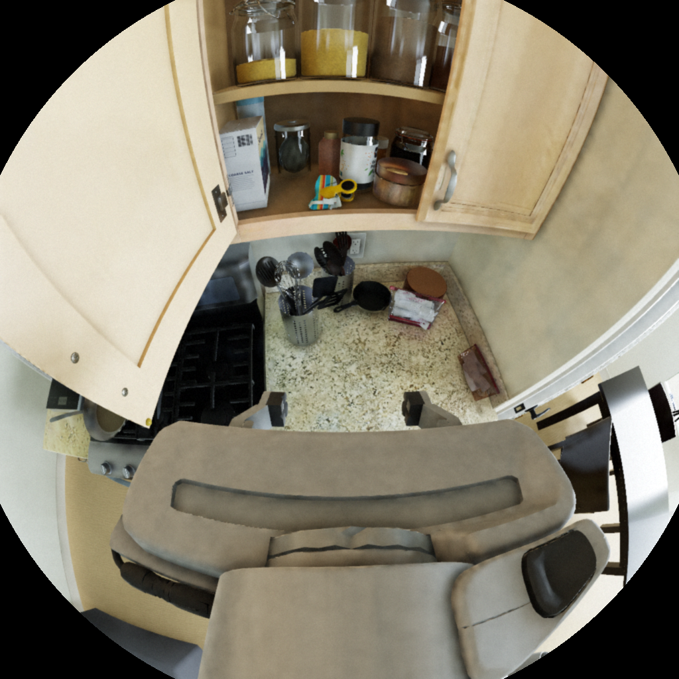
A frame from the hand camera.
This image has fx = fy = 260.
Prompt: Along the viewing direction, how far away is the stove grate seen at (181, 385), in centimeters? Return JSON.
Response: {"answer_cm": 73.3}

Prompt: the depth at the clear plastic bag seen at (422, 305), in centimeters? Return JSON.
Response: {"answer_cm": 87.7}

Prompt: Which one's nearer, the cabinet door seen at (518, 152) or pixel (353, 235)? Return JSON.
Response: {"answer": "cabinet door seen at (518, 152)"}

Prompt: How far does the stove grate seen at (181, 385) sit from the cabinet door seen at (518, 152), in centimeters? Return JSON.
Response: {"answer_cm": 107.2}

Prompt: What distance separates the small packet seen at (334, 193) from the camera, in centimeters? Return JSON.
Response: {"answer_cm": 44.1}

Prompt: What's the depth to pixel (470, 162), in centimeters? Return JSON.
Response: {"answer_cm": 34.4}

